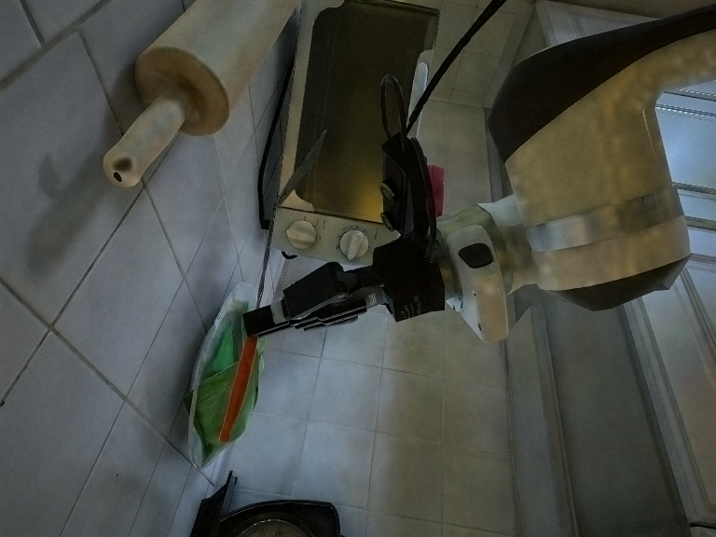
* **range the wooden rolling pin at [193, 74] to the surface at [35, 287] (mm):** 143
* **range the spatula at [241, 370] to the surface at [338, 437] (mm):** 362
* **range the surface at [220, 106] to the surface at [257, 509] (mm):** 522
